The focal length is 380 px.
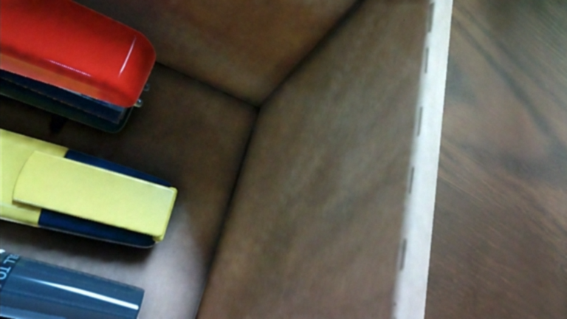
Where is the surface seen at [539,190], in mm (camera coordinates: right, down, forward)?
(148, 18, 220)

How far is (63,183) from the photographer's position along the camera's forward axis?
0.11 metres

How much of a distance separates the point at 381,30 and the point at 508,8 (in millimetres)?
228

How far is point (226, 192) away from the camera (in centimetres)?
14.2

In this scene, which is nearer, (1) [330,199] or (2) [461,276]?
(1) [330,199]

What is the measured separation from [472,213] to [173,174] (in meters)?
0.15

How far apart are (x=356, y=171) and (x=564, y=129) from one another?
245 mm

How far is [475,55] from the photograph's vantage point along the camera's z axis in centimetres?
22.7

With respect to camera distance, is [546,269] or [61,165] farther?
[546,269]

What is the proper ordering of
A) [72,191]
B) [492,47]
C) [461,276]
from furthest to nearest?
[492,47] > [461,276] > [72,191]

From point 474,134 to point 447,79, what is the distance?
0.110 feet

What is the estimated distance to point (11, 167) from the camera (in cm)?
10.5

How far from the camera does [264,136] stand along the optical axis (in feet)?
0.44

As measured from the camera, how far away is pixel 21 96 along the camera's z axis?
4.61 inches

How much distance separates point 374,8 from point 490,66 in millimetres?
178

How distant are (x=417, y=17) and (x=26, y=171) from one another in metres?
0.10

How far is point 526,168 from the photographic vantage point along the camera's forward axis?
22.0cm

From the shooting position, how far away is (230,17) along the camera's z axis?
0.11m

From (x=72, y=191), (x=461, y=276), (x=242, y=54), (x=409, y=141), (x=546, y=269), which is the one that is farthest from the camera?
(x=546, y=269)

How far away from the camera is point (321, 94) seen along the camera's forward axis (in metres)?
0.10

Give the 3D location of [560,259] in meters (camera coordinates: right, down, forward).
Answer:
(0.155, 0.056, 0.213)

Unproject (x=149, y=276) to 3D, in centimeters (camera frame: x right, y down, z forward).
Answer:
(-4.4, 3.8, 12.5)

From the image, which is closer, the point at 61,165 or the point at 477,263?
the point at 61,165
